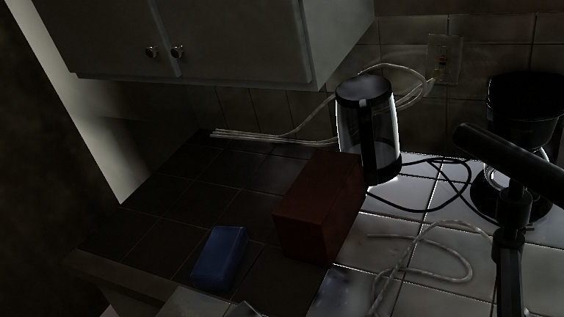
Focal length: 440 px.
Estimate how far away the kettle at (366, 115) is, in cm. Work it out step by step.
Physical size ≈ 26.0 cm
Edge pixels: (362, 75), (373, 186)
Apparent size = √((373 − 362)² + (186 − 75)²) = 112 px
Distance = focal length × physical size / apparent size = 440 × 26.0 / 112 = 102.1 cm
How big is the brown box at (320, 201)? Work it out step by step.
Physical size ≈ 26.0 cm
Edge pixels: (292, 258), (345, 152)
Apparent size = √((345 − 292)² + (258 − 152)²) = 119 px
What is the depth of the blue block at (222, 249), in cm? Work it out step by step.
Physical size ≈ 15.1 cm
Edge pixels: (206, 289), (232, 226)
Apparent size = √((232 − 206)² + (289 − 226)²) = 68 px
Distance = focal length × physical size / apparent size = 440 × 15.1 / 68 = 97.7 cm
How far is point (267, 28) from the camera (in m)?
0.704
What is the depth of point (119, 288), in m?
0.996
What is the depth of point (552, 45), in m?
0.842
